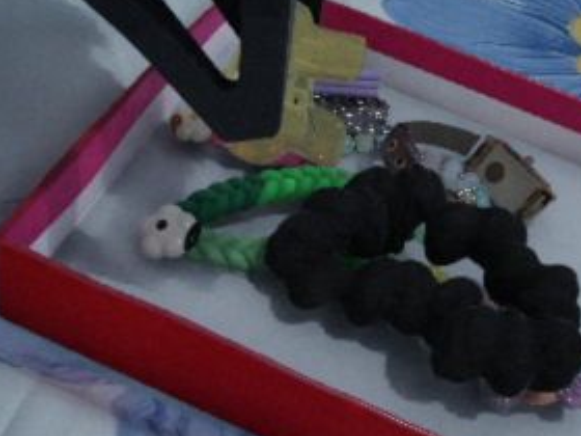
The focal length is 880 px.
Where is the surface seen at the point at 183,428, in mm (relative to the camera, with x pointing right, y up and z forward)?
(-29, -57, 236)

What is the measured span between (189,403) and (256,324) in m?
0.038

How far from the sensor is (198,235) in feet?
0.898

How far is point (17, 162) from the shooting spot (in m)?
0.283

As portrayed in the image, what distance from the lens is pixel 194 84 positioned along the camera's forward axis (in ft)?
0.651

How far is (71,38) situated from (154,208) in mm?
76

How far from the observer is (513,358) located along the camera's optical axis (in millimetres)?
247

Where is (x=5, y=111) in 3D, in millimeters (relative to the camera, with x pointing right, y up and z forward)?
(-96, 36, 292)

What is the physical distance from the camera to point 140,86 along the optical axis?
299 millimetres

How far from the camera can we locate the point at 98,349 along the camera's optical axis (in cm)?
24.0

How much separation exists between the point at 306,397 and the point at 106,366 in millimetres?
59

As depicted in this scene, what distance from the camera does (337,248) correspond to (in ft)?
0.891

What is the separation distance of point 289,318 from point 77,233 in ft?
0.237

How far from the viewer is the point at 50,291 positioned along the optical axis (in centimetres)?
23.0

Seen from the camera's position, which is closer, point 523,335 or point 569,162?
point 523,335
